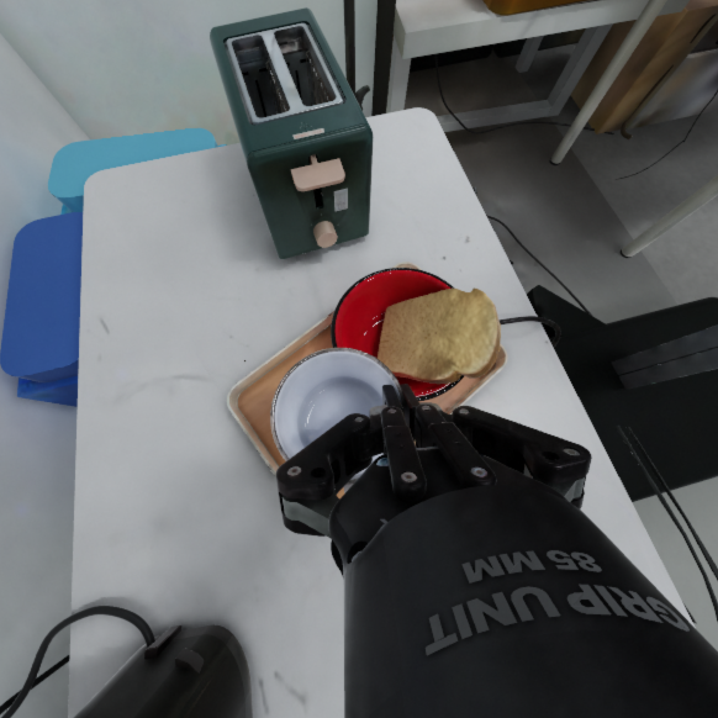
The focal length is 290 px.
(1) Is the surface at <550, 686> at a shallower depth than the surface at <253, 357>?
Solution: Yes
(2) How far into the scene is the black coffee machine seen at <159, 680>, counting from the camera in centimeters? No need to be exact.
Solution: 22
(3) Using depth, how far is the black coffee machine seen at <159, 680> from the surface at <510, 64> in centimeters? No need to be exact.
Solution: 217
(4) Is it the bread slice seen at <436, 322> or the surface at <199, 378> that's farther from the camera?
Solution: surface at <199, 378>
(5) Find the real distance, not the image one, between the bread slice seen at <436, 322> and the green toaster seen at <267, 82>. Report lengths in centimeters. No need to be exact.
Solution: 36
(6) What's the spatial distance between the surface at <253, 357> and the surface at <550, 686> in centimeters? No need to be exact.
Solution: 38
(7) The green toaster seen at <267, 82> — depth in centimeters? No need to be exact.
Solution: 36
